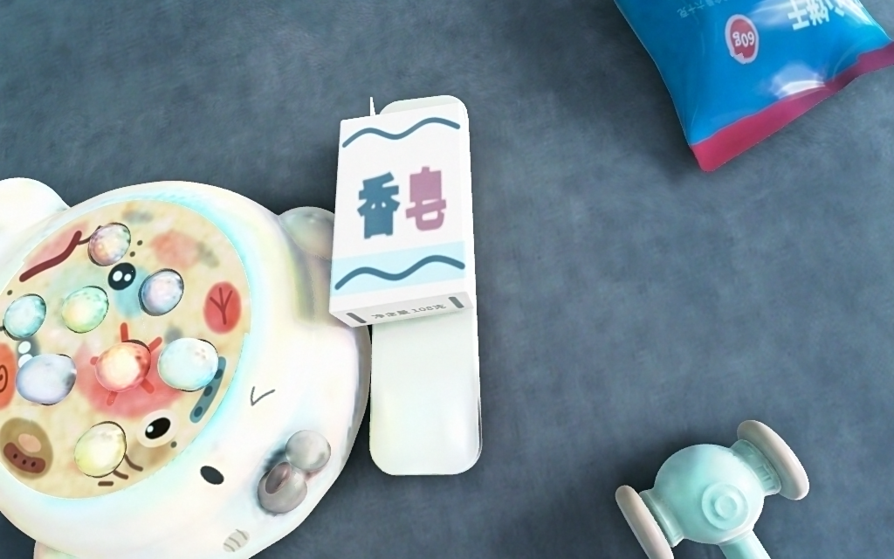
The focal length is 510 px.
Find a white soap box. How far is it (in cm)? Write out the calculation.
Position in the image: (405, 248)
Opposite edges: (402, 111), (402, 319)
Size in pixels = 319 − 111 = 208 px
Physical size ≈ 10.1 cm
Distance from the camera = focal length × physical size / size in pixels = 510 × 10.1 / 208 = 24.8 cm
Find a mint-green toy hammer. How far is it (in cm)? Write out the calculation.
Position in the image: (722, 493)
Opposite edges: (641, 546), (802, 465)
Size in pixels = √((802 − 641)² + (546 − 465)²) = 180 px
Physical size ≈ 6.9 cm
Distance from the camera = focal length × physical size / size in pixels = 510 × 6.9 / 180 = 19.6 cm
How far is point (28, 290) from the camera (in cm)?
26.4
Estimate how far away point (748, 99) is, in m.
0.27
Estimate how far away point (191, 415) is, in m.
0.23
